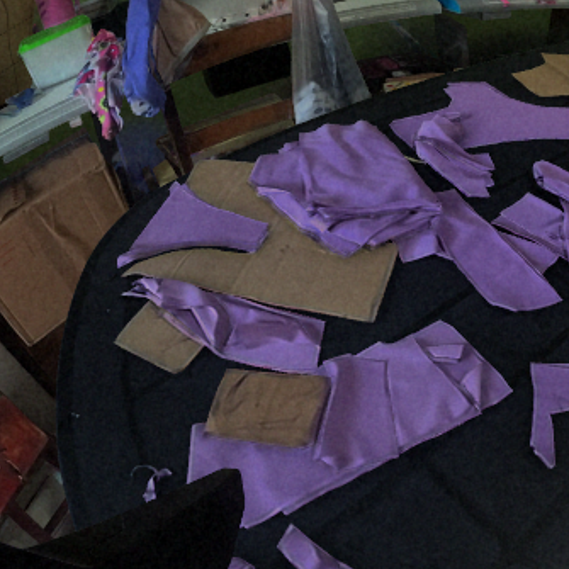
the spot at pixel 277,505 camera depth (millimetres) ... 271
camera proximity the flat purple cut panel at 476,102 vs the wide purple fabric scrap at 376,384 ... wide purple fabric scrap
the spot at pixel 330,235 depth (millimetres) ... 434
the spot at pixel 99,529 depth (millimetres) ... 68
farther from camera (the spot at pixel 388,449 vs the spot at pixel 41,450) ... spot at pixel 41,450
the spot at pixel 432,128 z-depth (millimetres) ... 531
